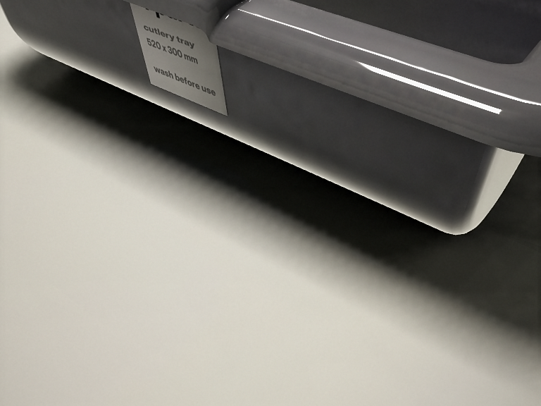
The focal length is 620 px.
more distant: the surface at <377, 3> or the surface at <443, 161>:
The surface at <377, 3>
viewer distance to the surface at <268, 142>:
24.8 cm
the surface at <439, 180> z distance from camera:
20.3 cm
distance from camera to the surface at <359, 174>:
22.6 cm
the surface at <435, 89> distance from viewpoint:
15.4 cm
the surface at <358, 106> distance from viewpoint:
20.4 cm
